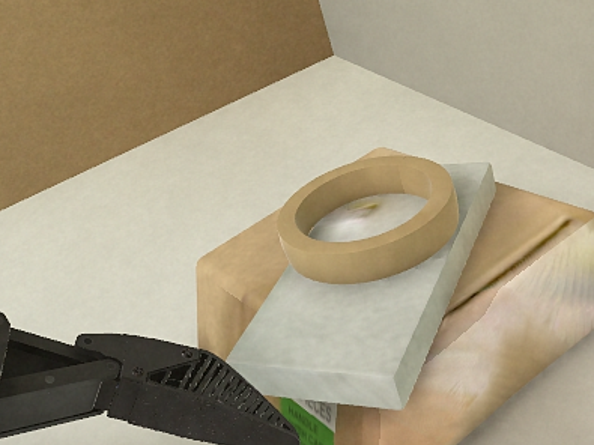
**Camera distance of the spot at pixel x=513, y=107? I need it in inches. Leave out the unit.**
26.9

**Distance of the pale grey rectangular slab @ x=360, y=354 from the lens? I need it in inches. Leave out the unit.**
14.6

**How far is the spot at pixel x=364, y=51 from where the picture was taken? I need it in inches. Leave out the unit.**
35.7

